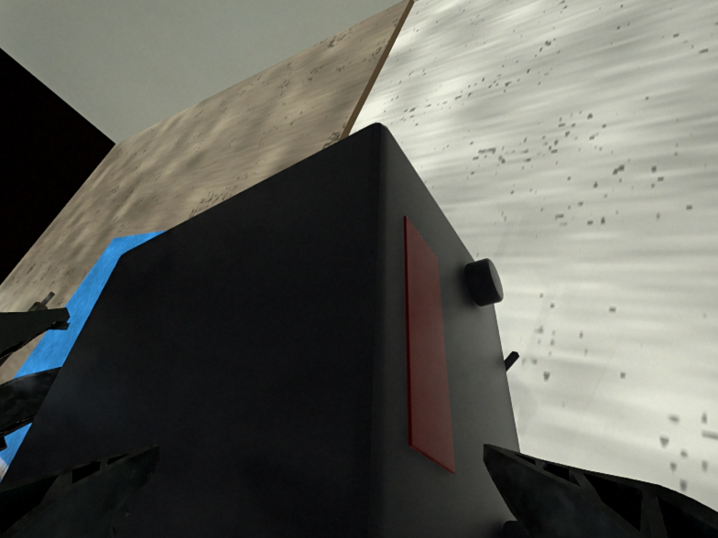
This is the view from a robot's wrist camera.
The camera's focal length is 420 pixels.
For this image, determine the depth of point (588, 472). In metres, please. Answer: 0.090
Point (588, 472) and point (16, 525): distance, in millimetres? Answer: 101
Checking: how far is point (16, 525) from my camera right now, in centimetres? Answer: 6.0
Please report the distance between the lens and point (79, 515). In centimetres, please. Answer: 7.3
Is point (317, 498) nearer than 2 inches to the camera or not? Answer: no
